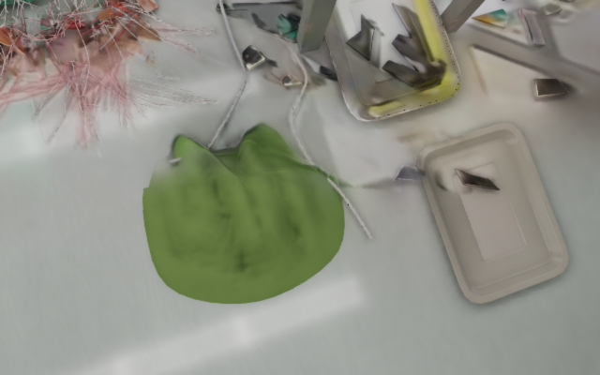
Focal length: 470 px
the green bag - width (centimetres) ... 29
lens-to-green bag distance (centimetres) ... 66
